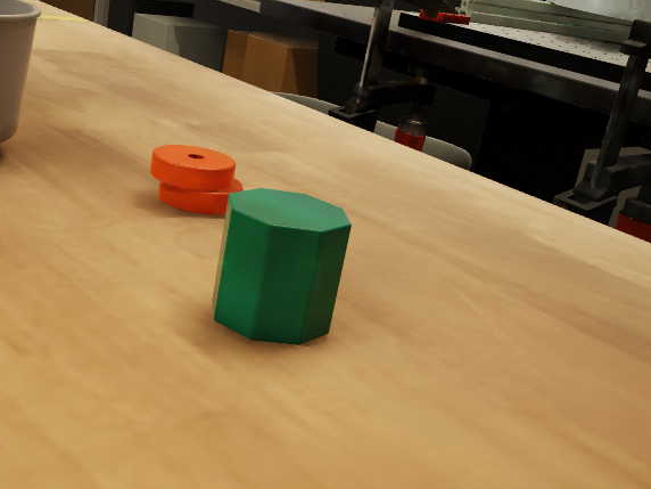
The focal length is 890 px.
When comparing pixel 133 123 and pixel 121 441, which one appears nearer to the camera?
pixel 121 441

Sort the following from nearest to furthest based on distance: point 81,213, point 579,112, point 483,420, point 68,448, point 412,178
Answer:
point 68,448, point 483,420, point 81,213, point 412,178, point 579,112

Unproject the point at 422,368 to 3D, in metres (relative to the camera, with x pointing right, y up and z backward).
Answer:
(0.030, -0.038, -0.276)

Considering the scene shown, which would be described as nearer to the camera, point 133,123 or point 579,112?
point 133,123

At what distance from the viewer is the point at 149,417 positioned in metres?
0.22

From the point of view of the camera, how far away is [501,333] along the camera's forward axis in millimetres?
315

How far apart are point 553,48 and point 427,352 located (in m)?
0.45

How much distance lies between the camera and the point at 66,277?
0.29m

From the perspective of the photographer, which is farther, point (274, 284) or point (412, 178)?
point (412, 178)

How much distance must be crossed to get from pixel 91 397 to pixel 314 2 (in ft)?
2.34

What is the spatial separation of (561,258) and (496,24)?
44.9 centimetres

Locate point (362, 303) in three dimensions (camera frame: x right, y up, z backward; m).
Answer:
(0.013, -0.021, -0.316)

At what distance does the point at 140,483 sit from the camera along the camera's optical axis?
19.5cm

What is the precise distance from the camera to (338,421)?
0.776 ft

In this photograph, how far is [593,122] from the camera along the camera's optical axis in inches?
26.18

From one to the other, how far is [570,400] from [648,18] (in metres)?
0.53

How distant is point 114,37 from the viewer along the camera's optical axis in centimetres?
79.0

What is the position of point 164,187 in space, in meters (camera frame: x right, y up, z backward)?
(-0.069, 0.024, -0.374)

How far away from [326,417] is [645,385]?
12.0 centimetres

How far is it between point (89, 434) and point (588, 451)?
0.442ft

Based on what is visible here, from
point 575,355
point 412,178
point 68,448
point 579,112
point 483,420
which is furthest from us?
point 579,112

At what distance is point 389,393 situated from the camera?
257mm

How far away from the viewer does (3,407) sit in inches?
8.33
